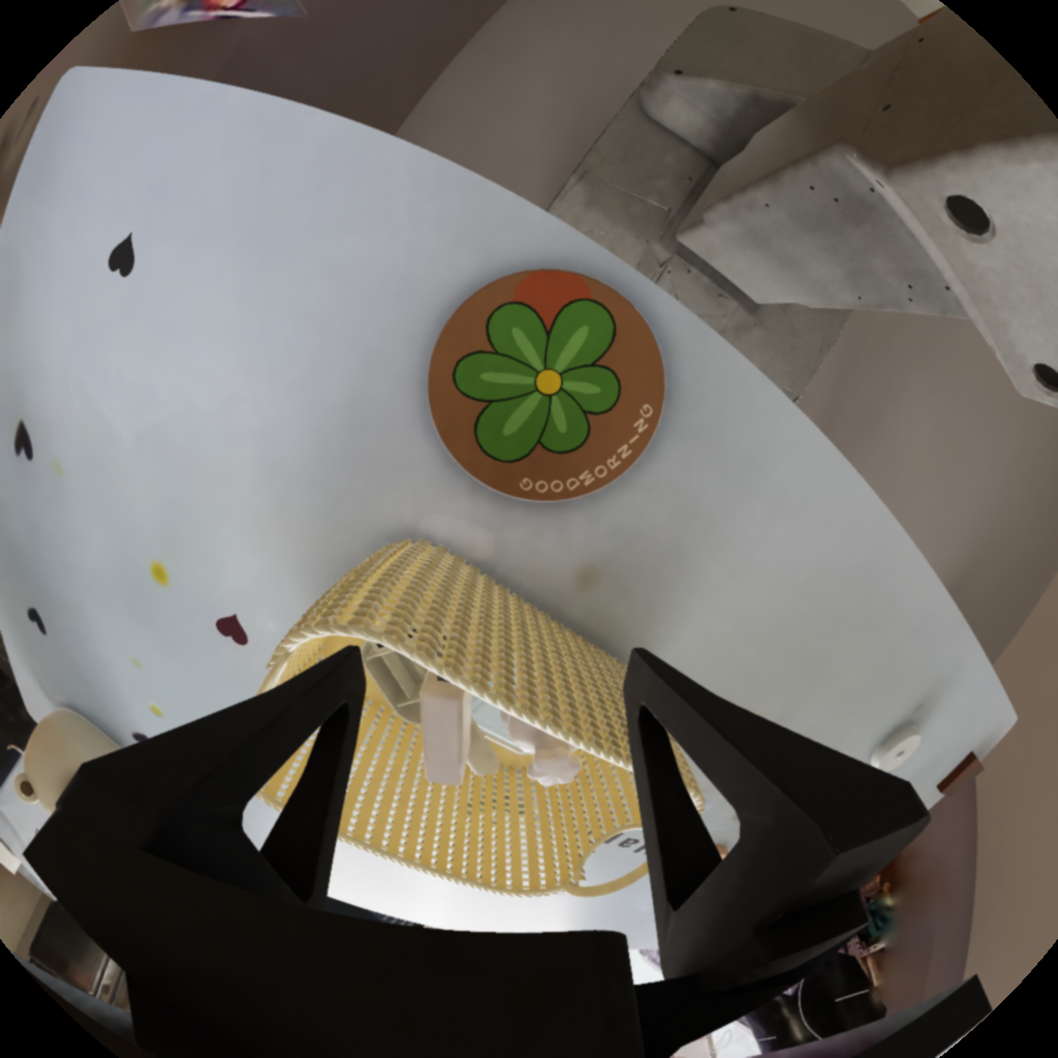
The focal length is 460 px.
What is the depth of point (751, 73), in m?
0.313
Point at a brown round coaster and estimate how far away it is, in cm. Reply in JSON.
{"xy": [562, 387], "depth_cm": 17.7}
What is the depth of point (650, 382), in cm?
17.7
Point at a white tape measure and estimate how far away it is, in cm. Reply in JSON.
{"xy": [893, 750], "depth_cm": 29.6}
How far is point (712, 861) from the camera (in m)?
0.074
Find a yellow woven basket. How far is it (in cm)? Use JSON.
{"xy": [449, 592], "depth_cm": 17.1}
